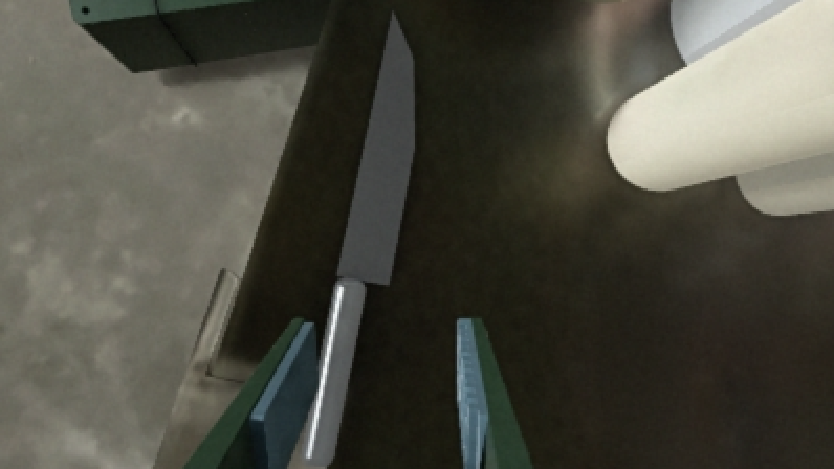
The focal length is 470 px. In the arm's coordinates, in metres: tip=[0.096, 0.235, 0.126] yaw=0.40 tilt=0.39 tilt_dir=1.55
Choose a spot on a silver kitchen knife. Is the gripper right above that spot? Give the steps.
Silver kitchen knife: pixel (390, 116)
Where the gripper would land: (369, 310)
Error right in the image ~ 0.012 m
Error up in the image ~ 0.129 m
Image right, in the arm's axes = (cos(yaw), sin(yaw)) = (cos(0.40), sin(0.40)) = (0.921, 0.389)
Image up, in the arm's axes = (-sin(yaw), cos(yaw)) = (-0.389, 0.921)
Move = error right * image right + error up * image up = 0.012 * (0.921, 0.389) + 0.129 * (-0.389, 0.921) = (-0.039, 0.123) m
Goal = tip + move = (0.096, 0.235) + (-0.039, 0.123) = (0.057, 0.358) m
Length of the move = sqrt((-0.039)**2 + 0.123**2) = 0.129 m
Lined up (within 0.02 m)? 0.129 >= 0.02, so no
